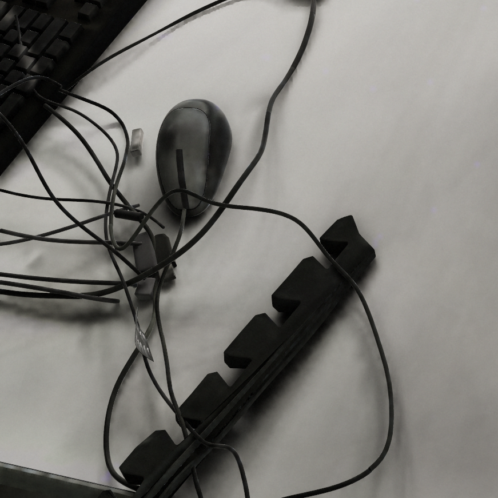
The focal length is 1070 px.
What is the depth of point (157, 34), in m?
1.045
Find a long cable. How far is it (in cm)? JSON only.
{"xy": [235, 191], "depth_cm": 82.9}
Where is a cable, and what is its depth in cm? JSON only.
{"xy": [377, 463], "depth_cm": 67.6}
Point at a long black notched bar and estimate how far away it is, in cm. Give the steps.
Position in the image: (257, 349)
Endpoints: (194, 430), (333, 265)
Apparent span = √((333 − 194)² + (430 − 265)²) = 216 px
Physical span ≈ 16.0 cm
Depth = focal length × physical span / apparent span = 1070 × 16.0 / 216 = 79.3 cm
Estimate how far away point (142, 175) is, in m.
0.928
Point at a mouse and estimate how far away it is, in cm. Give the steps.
Position in the image: (182, 141)
Endpoints: (156, 144), (230, 152)
Apparent span = √((230 − 156)² + (152 − 144)²) = 74 px
Physical span ≈ 6.3 cm
Depth = focal length × physical span / apparent span = 1070 × 6.3 / 74 = 91.1 cm
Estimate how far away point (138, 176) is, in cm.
92.8
